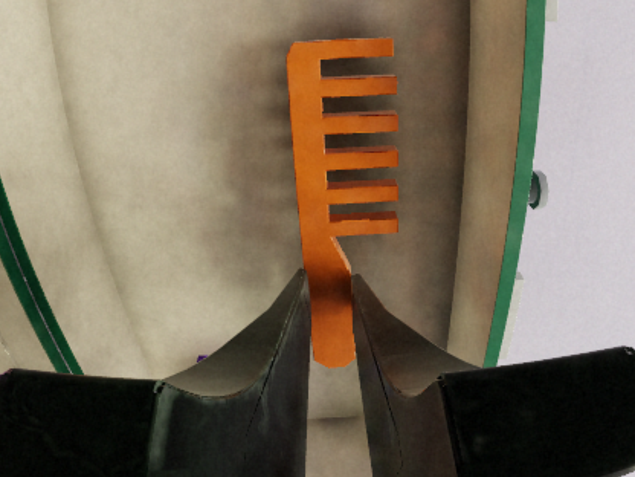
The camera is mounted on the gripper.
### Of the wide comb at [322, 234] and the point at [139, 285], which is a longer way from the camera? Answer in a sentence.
Comparing how far the wide comb at [322, 234] and the point at [139, 285] are from the camera, the farther is the point at [139, 285].

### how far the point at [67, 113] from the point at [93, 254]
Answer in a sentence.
A string stretched from the point at [67, 113] to the point at [93, 254] would measure 54 mm.

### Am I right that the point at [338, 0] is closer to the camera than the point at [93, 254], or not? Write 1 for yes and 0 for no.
1

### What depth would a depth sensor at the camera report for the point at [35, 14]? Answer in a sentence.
In this image, the depth of the point at [35, 14] is roughly 117 mm.

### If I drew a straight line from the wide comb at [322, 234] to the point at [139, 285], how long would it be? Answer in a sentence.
A string stretched from the wide comb at [322, 234] to the point at [139, 285] would measure 88 mm.

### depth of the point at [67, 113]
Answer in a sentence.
From where the picture was taken, the point at [67, 113] is about 143 mm away.

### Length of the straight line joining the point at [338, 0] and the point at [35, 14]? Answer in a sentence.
The straight-line distance between the point at [338, 0] and the point at [35, 14] is 99 mm.

